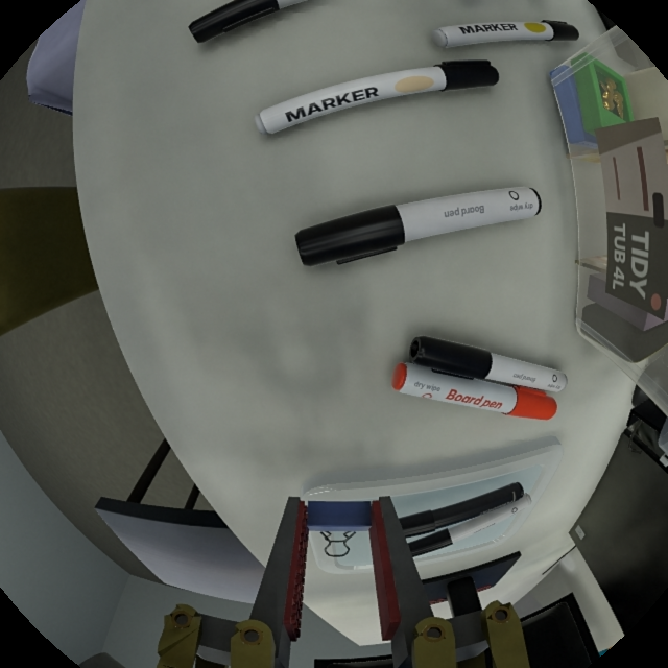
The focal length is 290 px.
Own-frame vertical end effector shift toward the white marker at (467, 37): Up
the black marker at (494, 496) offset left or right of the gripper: Right by 0.13 metres
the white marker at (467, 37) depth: 0.08 metres
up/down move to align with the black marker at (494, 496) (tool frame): Down by 0.07 metres
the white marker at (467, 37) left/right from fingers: Right by 0.07 metres
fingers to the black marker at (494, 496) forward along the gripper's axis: 0.07 metres
